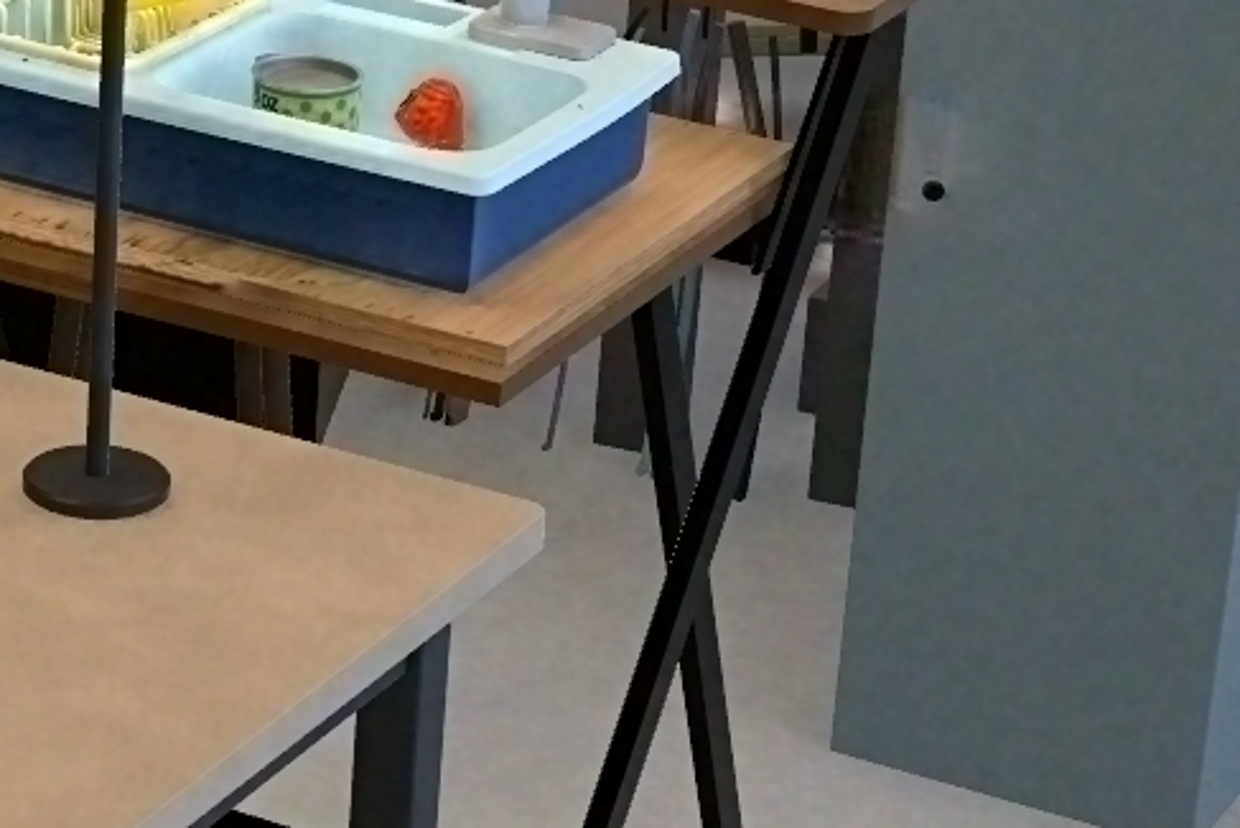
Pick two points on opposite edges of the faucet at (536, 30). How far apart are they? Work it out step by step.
Actual size: about 8.1 cm
Endpoints: (476, 17), (610, 47)
Size in the image = sqrt((610 - 476)^2 + (47 - 17)^2) = 137 px
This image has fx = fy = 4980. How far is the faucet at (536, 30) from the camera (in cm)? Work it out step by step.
Distance = focal length * actual size / size in the image = 4980 * 8.1 / 137 = 294.4 cm
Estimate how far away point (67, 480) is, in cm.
252.7
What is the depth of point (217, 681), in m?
2.347
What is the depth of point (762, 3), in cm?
296.6
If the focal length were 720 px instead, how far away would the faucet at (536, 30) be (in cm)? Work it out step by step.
Distance = focal length * actual size / size in the image = 720 * 8.1 / 137 = 42.6 cm
